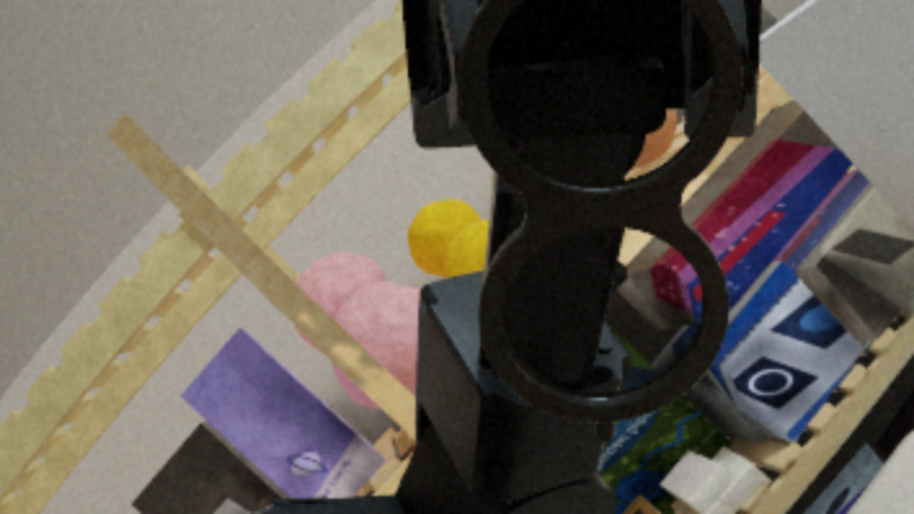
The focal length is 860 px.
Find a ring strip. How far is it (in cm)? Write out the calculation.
Position in the image: (584, 205)
Edges: (459, 86), (741, 86)
Apparent size = 741 - 459 = 282 px
True size ≈ 5.4 cm
Depth = focal length · true size / apparent size = 860 · 5.4 / 282 = 16.5 cm
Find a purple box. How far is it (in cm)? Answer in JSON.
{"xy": [264, 427], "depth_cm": 108.4}
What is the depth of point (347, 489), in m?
1.114
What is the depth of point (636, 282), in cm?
139.1
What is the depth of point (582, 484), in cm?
47.8
